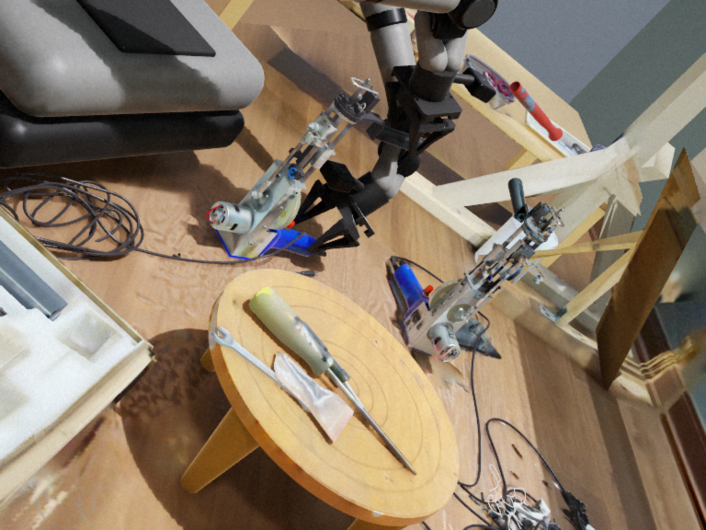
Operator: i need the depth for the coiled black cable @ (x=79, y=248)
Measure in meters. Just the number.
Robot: 1.19
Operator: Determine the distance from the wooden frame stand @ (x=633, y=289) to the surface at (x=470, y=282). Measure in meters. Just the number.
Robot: 0.51
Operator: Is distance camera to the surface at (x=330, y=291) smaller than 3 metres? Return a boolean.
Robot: True
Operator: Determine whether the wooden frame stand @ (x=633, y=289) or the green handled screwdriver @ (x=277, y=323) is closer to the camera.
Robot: green handled screwdriver
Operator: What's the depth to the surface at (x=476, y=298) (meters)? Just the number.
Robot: 1.56
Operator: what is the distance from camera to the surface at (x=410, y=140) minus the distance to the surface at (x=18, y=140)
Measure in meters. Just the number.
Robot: 0.29
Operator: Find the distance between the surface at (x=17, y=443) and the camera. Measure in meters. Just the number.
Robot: 0.83
